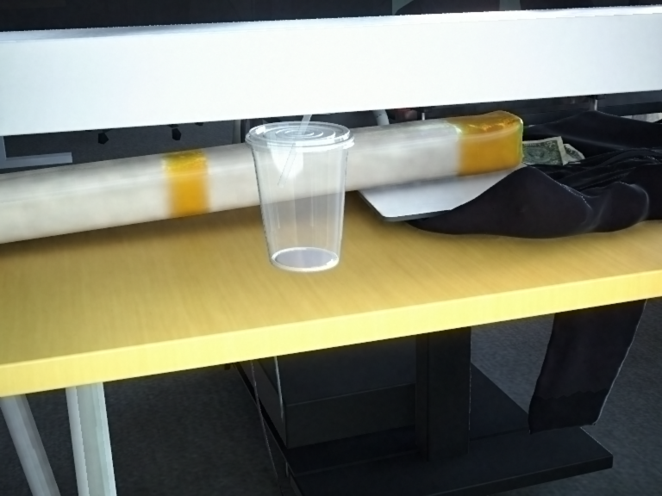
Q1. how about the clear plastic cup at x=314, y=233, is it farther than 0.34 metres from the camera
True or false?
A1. True

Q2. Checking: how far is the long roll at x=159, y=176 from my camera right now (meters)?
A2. 0.901

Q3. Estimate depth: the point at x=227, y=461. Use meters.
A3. 1.836

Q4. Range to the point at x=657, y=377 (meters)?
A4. 2.120

